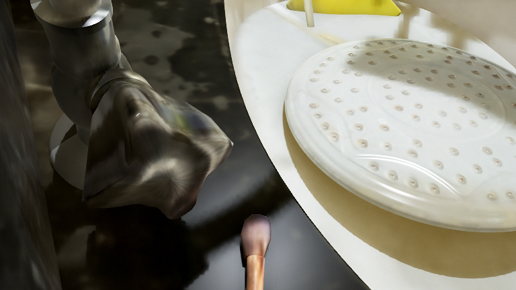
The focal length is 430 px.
Does the metallic tap knob surpass 0.7 inches in width? (yes/no)
=> Yes
In this picture, how far from the camera is the makeup brush? Use inches. No need to be exact.
=> 6 inches
Estimate the camera's range to the thin cream strip. Use inches. No need to be exact.
=> 14 inches
